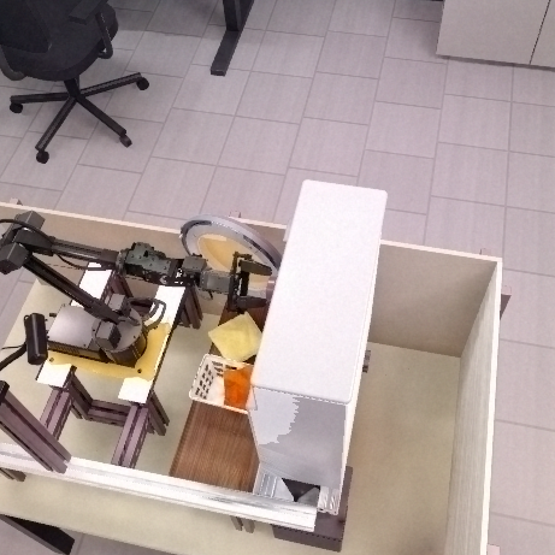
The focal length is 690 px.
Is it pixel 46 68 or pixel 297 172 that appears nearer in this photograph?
pixel 46 68

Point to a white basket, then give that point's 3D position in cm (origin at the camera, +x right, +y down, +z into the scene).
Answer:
[217, 388], at (-12.8, 23.5, 146.9)

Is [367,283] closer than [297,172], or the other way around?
[367,283]

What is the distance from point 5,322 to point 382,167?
162.6 centimetres

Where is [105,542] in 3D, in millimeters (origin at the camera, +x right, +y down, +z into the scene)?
(-532, 818, 2157)

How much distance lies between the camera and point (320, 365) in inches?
37.92

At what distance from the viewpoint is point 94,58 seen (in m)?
2.71

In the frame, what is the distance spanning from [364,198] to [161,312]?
526 millimetres

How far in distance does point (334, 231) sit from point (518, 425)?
4.912 ft

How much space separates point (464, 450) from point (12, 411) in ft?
2.70

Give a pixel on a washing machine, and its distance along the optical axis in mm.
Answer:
(300,431), 1075 mm

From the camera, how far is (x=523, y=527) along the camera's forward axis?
2.11 metres

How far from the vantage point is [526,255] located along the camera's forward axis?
2625mm

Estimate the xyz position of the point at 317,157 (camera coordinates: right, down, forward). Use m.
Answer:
(0.172, -0.522, 2.950)

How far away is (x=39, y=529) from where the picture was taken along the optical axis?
75.00 inches

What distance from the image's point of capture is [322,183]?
113.7 cm

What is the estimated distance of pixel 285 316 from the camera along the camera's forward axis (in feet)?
3.31

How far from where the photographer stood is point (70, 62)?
8.666 feet

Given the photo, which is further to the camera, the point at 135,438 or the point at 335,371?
the point at 135,438
